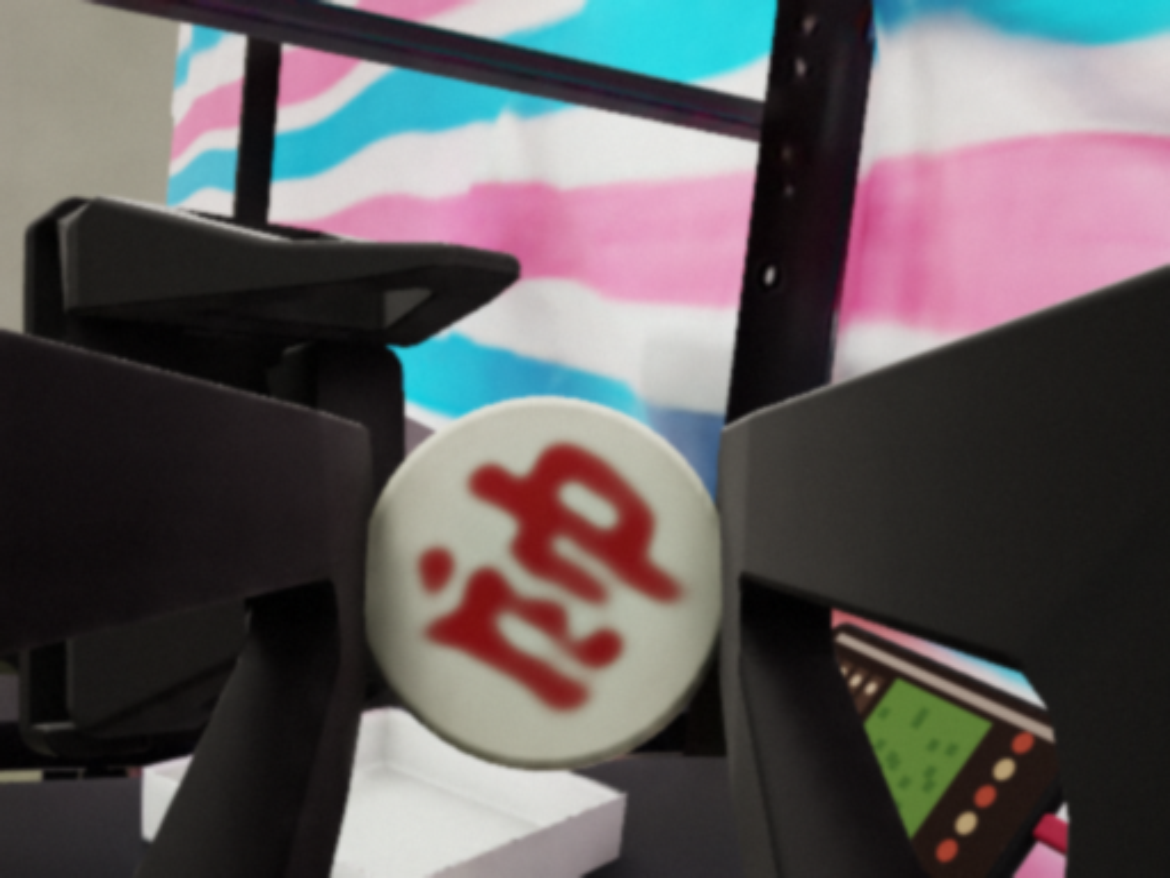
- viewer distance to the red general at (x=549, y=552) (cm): 9
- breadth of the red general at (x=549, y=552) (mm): 25
